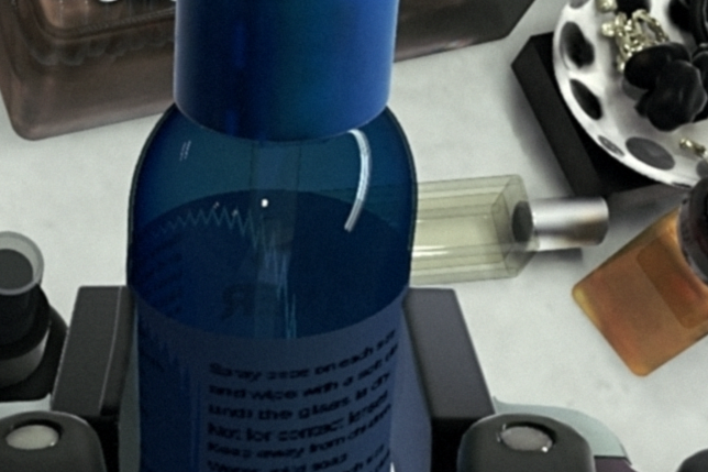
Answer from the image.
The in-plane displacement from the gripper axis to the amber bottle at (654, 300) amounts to 141 mm to the right and 128 mm down.
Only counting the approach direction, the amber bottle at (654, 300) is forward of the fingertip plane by 327 mm.
